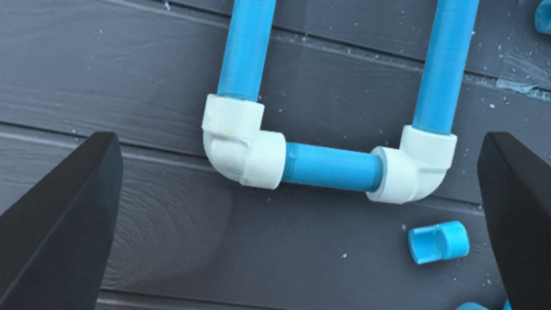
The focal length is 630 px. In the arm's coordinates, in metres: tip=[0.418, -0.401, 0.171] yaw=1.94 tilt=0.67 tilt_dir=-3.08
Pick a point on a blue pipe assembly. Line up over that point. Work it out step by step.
Blue pipe assembly: pixel (254, 165)
Spot straight below the gripper: (191, 114)
Offset right in the picture: about 0.028 m
Offset up in the picture: about -0.025 m
Picture right, in the arm's axes = (cos(yaw), sin(yaw)) = (cos(1.94), sin(1.94)) = (-0.361, 0.933)
Picture up, in the arm's axes = (-sin(yaw), cos(yaw)) = (-0.933, -0.361)
Move = offset right * picture right + offset up * picture up = 0.028 * (-0.361, 0.933) + (-0.025) * (-0.933, -0.361) = (0.013, 0.035) m
Target = tip + move = (0.418, -0.401) + (0.013, 0.035) = (0.431, -0.366) m
Distance to move = sqrt(0.013^2 + 0.035^2) = 0.037 m
Lined up already (within 0.02 m)? 0.037 >= 0.02, so no
